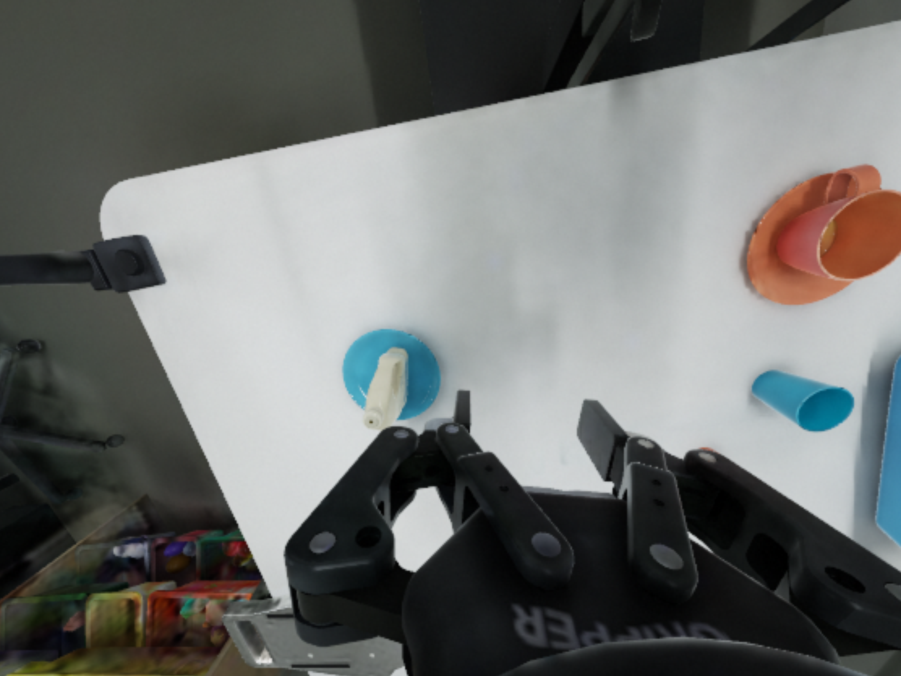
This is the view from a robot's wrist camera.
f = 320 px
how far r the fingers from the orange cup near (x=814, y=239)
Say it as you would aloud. Two hundred fifty-two millimetres.
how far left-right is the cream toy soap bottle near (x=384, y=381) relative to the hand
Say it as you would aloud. Left: ninety-five millimetres.
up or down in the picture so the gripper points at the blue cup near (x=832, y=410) Down.
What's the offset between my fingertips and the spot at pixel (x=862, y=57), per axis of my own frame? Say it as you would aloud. Right: two hundred forty-one millimetres, up: two hundred four millimetres, forward: one hundred forty-seven millimetres.
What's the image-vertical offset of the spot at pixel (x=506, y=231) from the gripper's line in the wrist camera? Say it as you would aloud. Up: ninety-four millimetres.
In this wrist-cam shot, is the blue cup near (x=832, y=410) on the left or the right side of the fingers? Right.
